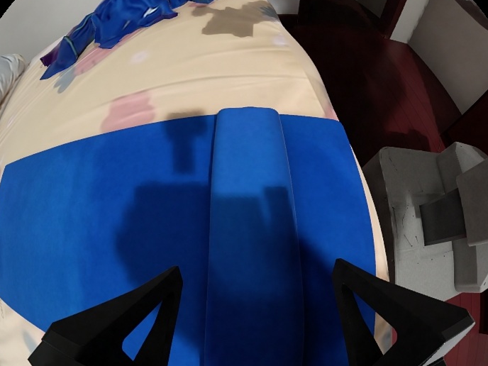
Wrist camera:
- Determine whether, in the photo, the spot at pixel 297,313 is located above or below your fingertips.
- In the photo, the spot at pixel 297,313 is below the fingertips.
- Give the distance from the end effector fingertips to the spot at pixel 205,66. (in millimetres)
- The spot at pixel 205,66 lies roughly 300 mm from the fingertips.
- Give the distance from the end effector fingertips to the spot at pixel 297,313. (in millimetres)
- The spot at pixel 297,313 lies roughly 63 mm from the fingertips.
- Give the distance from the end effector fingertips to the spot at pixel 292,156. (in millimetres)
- The spot at pixel 292,156 lies roughly 137 mm from the fingertips.
